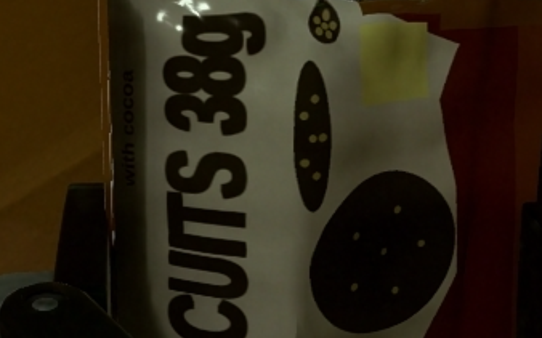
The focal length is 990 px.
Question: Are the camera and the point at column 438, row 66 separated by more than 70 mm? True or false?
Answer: True.

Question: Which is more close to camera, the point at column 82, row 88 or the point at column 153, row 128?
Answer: The point at column 153, row 128.

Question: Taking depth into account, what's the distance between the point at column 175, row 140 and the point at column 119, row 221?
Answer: 17 mm.

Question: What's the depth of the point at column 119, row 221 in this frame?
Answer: 152 mm.

